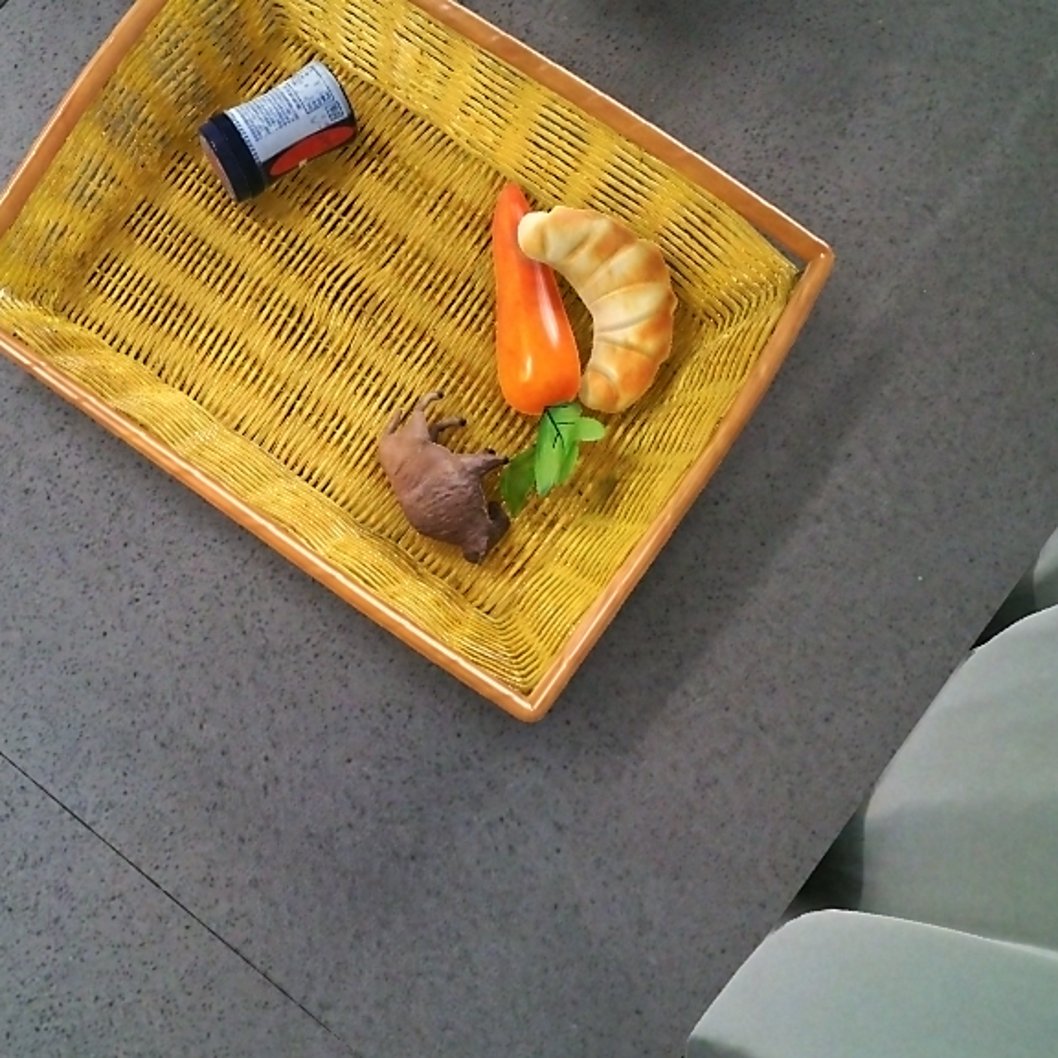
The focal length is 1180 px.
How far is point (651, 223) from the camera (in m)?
0.625
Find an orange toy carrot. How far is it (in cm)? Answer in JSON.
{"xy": [531, 291], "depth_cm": 61.5}
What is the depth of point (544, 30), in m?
0.694
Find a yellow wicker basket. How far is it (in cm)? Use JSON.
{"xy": [561, 630], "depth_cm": 56.6}
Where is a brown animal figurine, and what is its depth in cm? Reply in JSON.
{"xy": [454, 515], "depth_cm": 59.6}
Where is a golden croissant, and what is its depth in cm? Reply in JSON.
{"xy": [575, 241], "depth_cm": 60.4}
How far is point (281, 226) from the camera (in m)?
0.675
